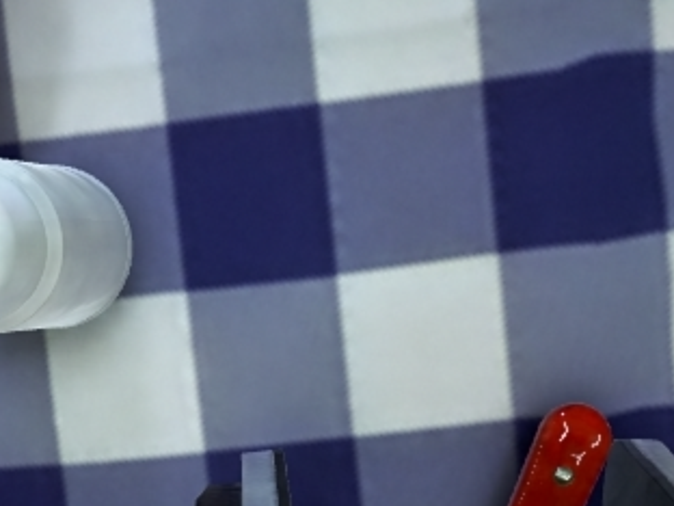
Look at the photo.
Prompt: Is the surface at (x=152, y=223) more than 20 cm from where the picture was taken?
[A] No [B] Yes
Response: [B] Yes

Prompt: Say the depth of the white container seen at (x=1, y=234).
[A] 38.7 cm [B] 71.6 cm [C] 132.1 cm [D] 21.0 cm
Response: [D] 21.0 cm

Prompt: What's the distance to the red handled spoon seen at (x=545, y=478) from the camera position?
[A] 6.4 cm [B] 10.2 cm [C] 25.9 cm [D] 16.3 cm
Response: [C] 25.9 cm

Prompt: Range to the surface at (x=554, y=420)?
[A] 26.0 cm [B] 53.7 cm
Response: [A] 26.0 cm

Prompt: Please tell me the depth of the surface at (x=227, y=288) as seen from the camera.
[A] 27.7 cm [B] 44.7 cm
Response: [A] 27.7 cm

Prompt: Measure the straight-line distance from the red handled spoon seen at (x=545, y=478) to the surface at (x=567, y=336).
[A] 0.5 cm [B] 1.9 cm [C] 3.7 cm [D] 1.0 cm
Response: [C] 3.7 cm

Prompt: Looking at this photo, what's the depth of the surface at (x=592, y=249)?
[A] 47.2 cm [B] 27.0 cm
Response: [B] 27.0 cm

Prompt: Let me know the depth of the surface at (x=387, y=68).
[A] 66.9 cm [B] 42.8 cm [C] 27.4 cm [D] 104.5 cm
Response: [C] 27.4 cm

